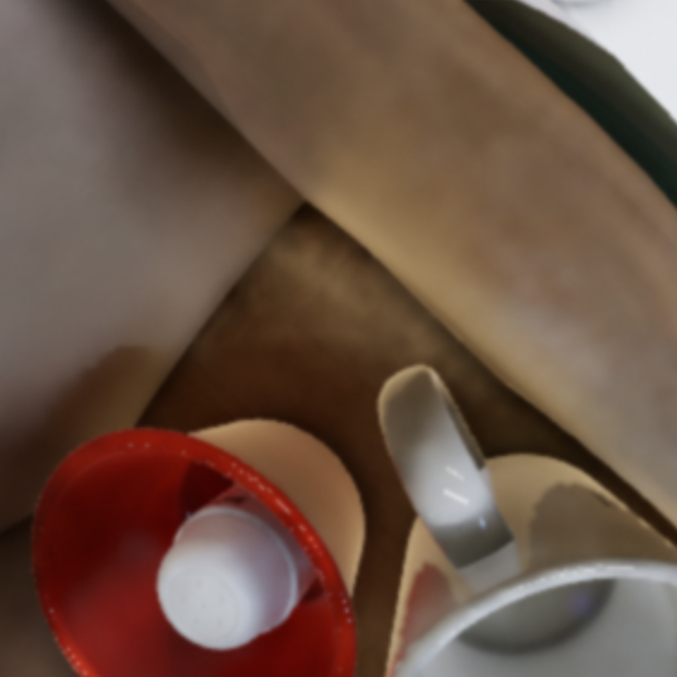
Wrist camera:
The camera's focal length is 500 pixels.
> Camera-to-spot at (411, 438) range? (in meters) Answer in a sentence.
It's 0.093 m away.
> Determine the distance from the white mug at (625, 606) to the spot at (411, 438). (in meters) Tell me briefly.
Roughly 0.113 m.
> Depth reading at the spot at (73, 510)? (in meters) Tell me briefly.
0.116 m or so.
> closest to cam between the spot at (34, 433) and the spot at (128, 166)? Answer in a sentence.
The spot at (128, 166) is closer to the camera.
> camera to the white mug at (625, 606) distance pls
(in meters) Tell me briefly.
Close to 0.130 m.
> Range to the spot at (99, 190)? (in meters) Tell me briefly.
Roughly 0.094 m from the viewpoint.
